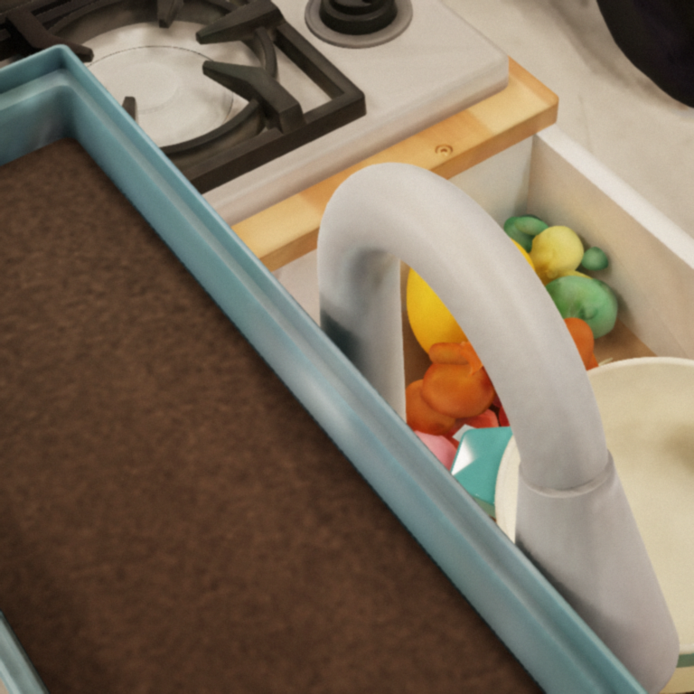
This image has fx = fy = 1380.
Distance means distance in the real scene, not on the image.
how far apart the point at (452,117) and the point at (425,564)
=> Around 13.5 in.
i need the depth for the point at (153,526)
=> Around 12.5 in.
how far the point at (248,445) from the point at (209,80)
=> Around 12.5 in.
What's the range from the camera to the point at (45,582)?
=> Around 12.2 in.
